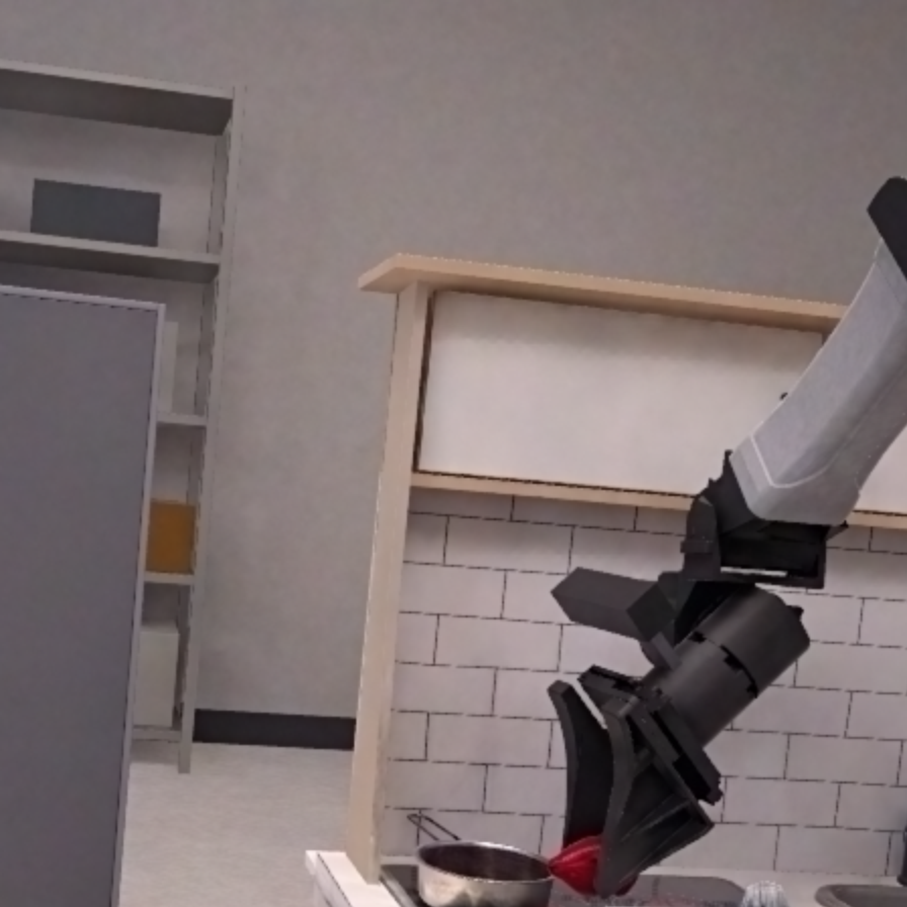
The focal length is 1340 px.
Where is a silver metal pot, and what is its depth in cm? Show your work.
Position in the image: (486, 871)
Edge pixels: (415, 857), (548, 902)
Apparent span = sqrt((548 - 415)^2 + (902 - 857)^2) = 140 px
Real span ≈ 9.2 cm
Depth = focal length * real span / apparent span = 1340 * 9.2 / 140 = 88.1 cm
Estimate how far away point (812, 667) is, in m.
1.070
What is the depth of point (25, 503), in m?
1.638
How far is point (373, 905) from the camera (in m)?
0.902
